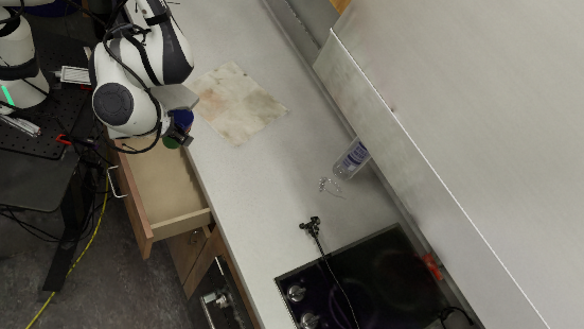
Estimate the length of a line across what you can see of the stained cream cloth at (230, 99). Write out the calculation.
Physical size ≈ 28.7 cm
Edge pixels: (204, 74), (261, 129)
Size in pixels = √((261 - 204)² + (129 - 74)²) = 79 px
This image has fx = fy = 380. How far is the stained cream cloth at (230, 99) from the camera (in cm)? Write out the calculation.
Depth = focal length · physical size / size in pixels = 380 · 28.7 / 79 = 138.1 cm
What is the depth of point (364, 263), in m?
1.10
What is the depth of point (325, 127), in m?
1.38
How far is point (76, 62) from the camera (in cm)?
119.3
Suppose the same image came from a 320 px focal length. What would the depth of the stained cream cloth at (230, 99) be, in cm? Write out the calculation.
Depth = focal length · physical size / size in pixels = 320 · 28.7 / 79 = 116.3 cm
